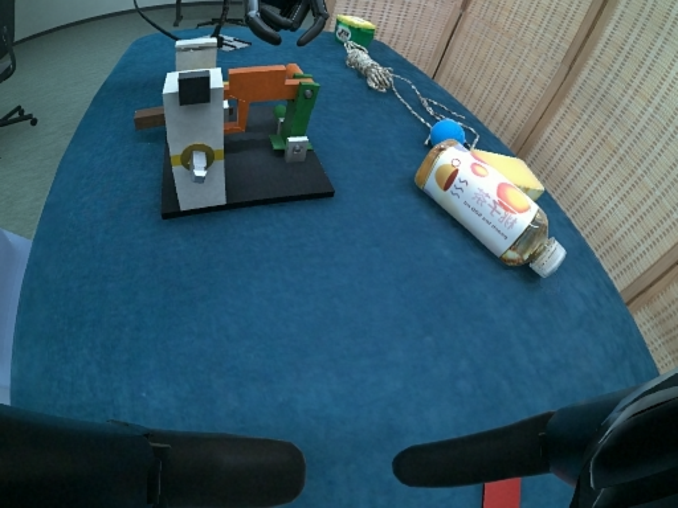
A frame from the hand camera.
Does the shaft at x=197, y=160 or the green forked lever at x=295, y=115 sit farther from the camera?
green forked lever
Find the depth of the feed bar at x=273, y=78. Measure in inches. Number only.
9
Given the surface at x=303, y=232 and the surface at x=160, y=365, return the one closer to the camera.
surface at x=160, y=365
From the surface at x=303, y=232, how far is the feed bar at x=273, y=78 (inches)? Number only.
6
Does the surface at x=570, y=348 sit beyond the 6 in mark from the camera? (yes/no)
yes
